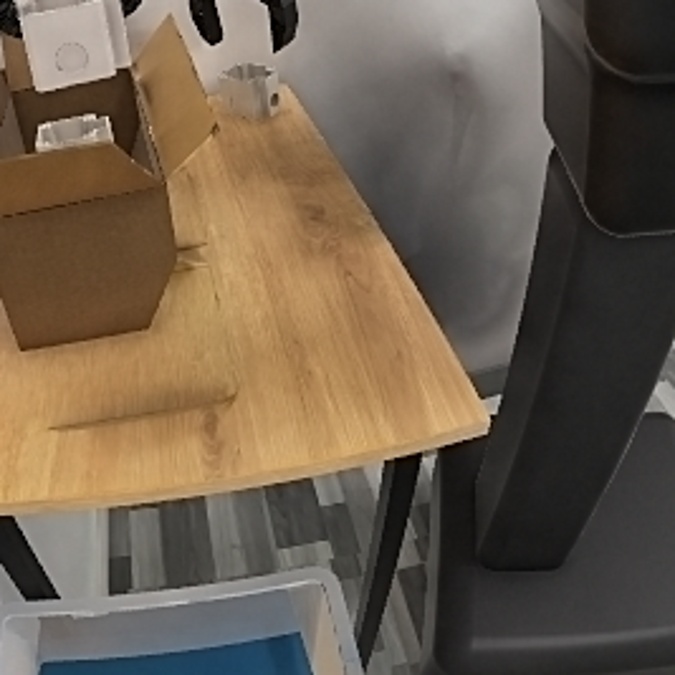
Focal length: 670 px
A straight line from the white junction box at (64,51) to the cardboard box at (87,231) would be 5.0in long.
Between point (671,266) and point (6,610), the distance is 27.0in.
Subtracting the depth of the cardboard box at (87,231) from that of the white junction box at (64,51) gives -2.6in.
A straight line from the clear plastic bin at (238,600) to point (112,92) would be 21.0in long.
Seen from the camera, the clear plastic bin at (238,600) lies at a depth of 24.0in.
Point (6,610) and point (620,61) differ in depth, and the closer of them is point (620,61).
